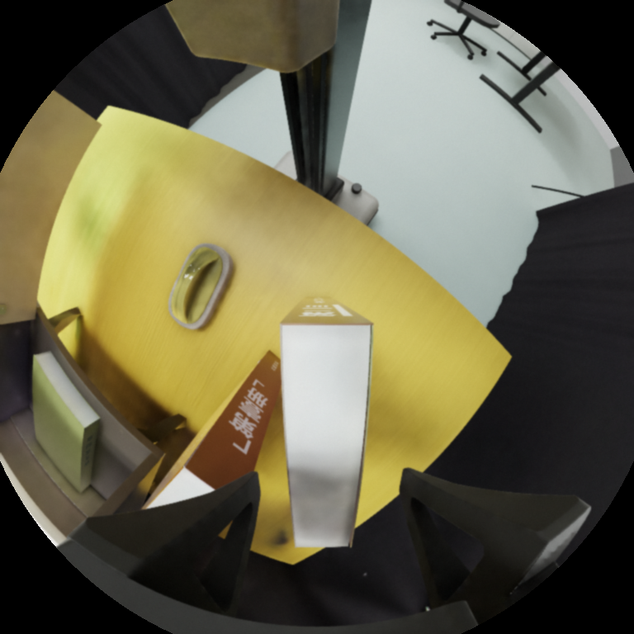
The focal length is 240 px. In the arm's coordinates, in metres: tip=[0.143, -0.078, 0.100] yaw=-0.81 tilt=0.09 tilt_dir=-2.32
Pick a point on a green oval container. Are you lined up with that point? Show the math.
Green oval container: pixel (194, 283)
Spot straight below the gripper: (329, 463)
Gap right in the image ≈ -0.180 m
Gap up in the image ≈ 0.097 m
Image right, in the arm's axes = (cos(yaw), sin(yaw)) = (cos(-0.81), sin(-0.81)) = (0.689, -0.724)
Image up, in the arm's axes = (-sin(yaw), cos(yaw)) = (0.724, 0.689)
Move = gap right × image right + gap up × image up = -0.180 × (0.689, -0.724) + 0.097 × (0.724, 0.689) = (-0.054, 0.197) m
New position = tip + move = (0.143, -0.078) + (-0.054, 0.197) = (0.089, 0.119) m
Distance to move = √((-0.054)² + 0.197²) = 0.204 m
Lined up (within 0.02 m)? 0.204 ≥ 0.02, so no
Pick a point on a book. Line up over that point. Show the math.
Book: pixel (315, 402)
Spot straight below the gripper: (329, 463)
Gap right in the image ≈ -0.007 m
Gap up in the image ≈ 0.035 m
Image right, in the arm's axes = (cos(yaw), sin(yaw)) = (cos(-0.81), sin(-0.81)) = (0.689, -0.724)
Image up, in the arm's axes = (-sin(yaw), cos(yaw)) = (0.724, 0.689)
Move = gap right × image right + gap up × image up = -0.007 × (0.689, -0.724) + 0.035 × (0.724, 0.689) = (0.021, 0.029) m
New position = tip + move = (0.143, -0.078) + (0.021, 0.029) = (0.164, -0.049) m
Distance to move = √(0.021² + 0.029²) = 0.036 m
Lined up before moving (within 0.02 m)? 0.036 ≥ 0.02, so no
